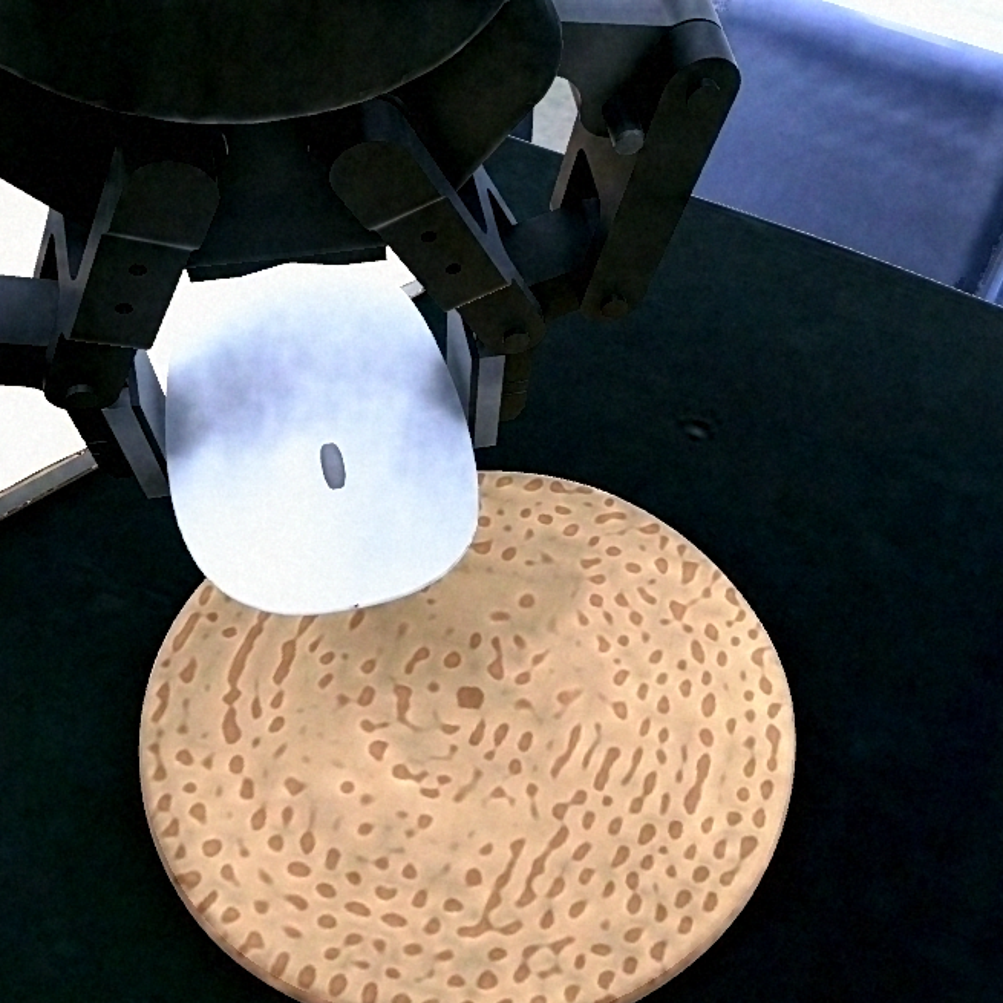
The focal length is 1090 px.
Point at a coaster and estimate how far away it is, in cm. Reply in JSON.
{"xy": [527, 826], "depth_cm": 24.4}
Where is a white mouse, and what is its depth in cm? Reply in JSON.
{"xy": [366, 421], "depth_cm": 21.5}
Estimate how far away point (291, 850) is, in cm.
23.6
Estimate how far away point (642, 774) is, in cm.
25.5
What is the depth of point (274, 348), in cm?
21.7
